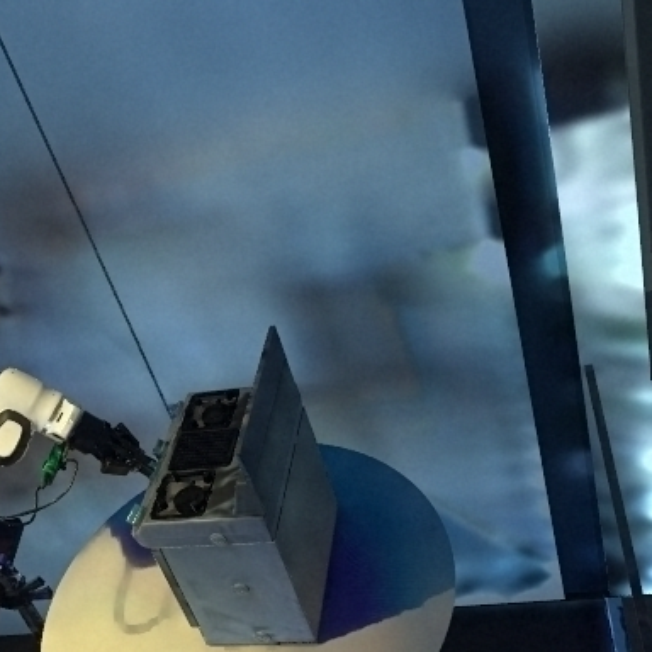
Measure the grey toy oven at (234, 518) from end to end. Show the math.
Actual size ≈ 53.8 cm
Opposite edges: (190, 392), (279, 645)
Size in the image = √((279 − 190)² + (645 − 392)²) = 268 px
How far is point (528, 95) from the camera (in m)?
2.169
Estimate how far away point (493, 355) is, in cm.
258.5
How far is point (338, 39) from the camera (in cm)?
213.5
